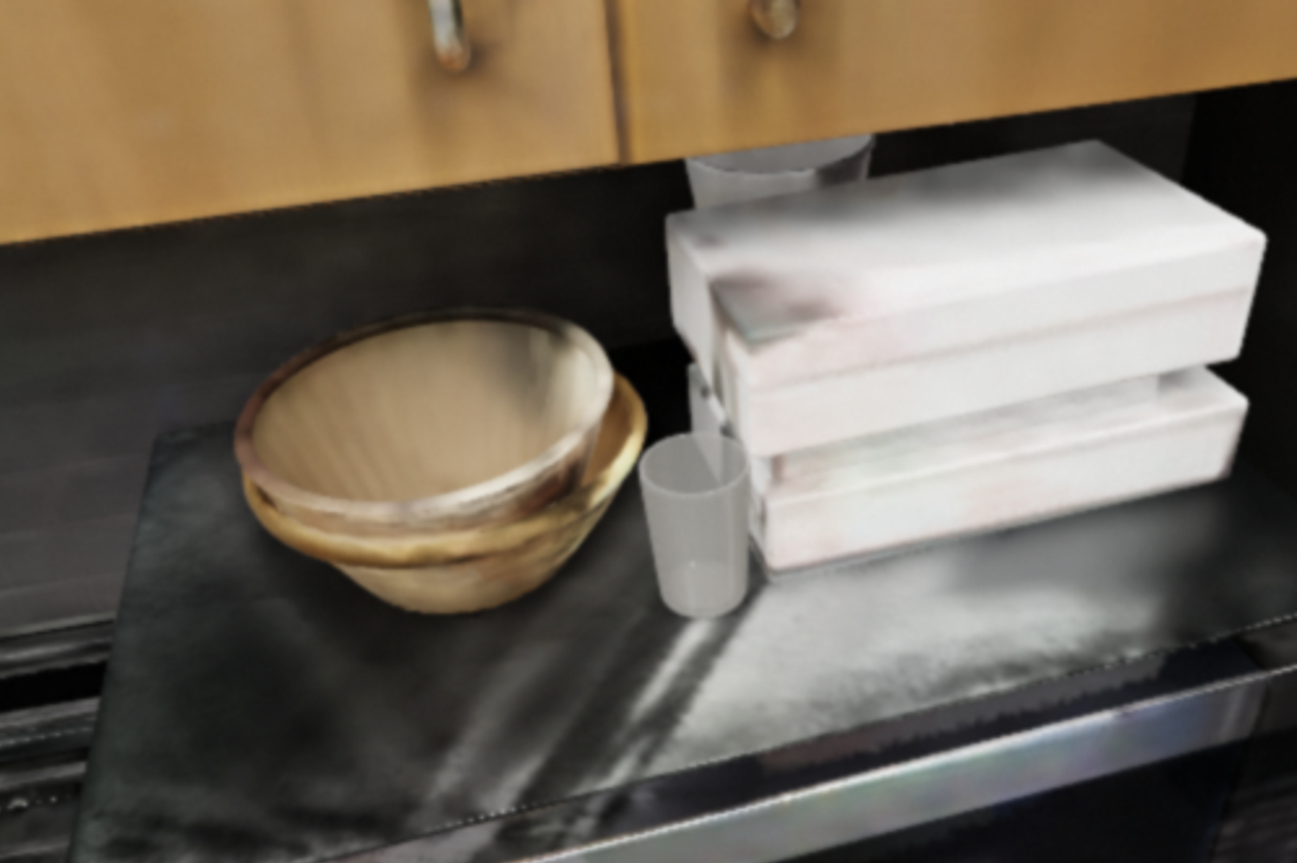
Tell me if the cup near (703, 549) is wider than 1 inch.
yes
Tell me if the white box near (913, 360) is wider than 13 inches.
no
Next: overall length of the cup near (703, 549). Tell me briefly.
Along its longest axis, the cup near (703, 549) measures 3.1 inches.
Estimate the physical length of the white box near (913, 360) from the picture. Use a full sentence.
Measured along its longest side, the white box near (913, 360) is about 9.8 inches.
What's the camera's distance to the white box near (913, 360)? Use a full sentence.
The distance from the camera to the white box near (913, 360) comes out to 18.3 inches.
